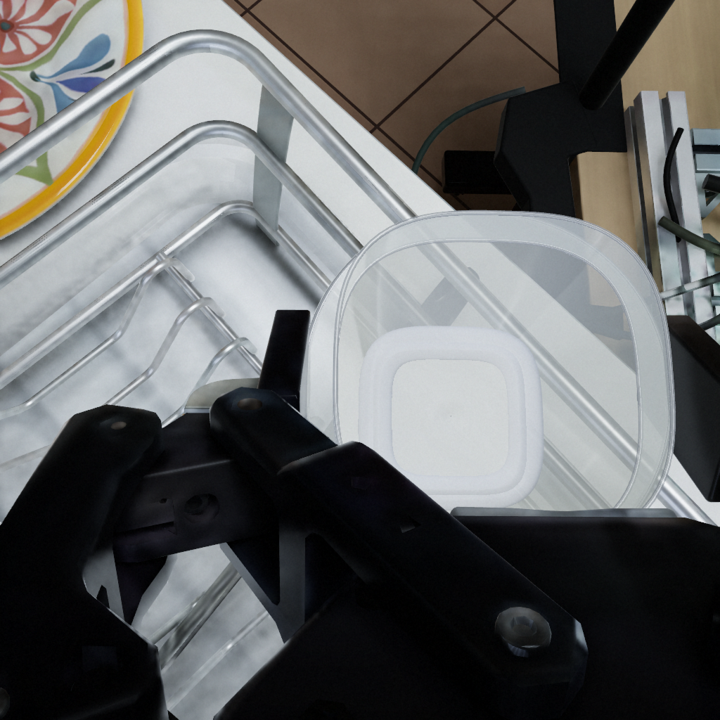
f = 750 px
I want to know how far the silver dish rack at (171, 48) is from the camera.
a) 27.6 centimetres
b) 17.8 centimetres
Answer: a
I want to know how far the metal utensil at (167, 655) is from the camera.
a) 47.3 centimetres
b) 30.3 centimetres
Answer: b
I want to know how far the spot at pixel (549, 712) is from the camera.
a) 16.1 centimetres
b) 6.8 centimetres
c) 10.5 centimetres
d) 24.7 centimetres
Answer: b
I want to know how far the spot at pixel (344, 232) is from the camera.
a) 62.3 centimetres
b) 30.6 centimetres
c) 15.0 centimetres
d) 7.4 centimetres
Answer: b
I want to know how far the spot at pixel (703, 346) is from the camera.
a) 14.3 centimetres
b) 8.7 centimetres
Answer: a
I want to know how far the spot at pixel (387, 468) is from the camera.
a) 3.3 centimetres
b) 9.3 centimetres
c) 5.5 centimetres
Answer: b
